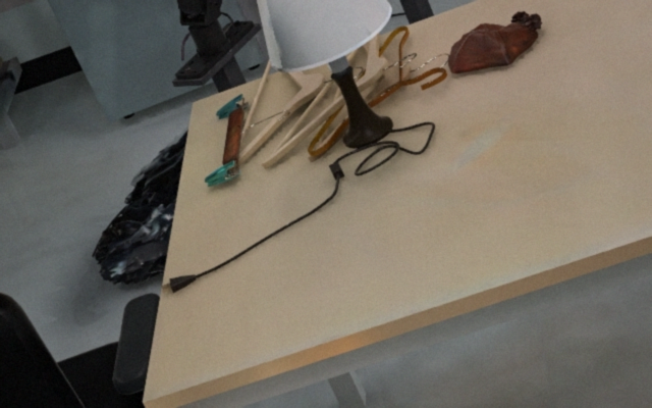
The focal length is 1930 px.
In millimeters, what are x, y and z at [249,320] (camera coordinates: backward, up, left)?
(-2917, -177, 116)

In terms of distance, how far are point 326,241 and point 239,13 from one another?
255.3cm

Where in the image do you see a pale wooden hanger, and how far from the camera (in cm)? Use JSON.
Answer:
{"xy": [310, 82], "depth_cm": 351.3}

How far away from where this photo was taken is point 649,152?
287.9 centimetres

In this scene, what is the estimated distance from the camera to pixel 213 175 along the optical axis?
3333 millimetres

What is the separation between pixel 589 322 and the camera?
390.8 cm

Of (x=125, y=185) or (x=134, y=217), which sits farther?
(x=125, y=185)

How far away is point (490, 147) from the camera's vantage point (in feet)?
10.125

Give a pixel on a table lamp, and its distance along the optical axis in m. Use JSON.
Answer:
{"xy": [292, 41], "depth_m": 3.116}

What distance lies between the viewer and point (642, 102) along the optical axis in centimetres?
301.8

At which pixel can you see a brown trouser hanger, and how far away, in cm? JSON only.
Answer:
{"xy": [221, 176], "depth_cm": 333.2}

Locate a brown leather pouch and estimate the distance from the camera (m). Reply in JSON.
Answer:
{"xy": [507, 42], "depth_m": 3.324}

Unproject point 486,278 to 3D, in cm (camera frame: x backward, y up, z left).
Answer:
(-275.6, -10.7, -22.9)

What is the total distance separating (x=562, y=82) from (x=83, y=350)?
1.830 meters

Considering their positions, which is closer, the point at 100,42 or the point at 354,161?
the point at 354,161

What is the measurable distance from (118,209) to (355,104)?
2.060 m

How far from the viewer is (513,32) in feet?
10.945

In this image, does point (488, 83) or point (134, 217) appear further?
point (134, 217)

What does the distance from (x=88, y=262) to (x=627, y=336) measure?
1.708 m

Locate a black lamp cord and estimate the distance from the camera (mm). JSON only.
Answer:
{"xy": [178, 283], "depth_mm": 3078}

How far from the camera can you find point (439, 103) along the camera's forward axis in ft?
10.794

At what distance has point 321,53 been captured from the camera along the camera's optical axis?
3107 millimetres
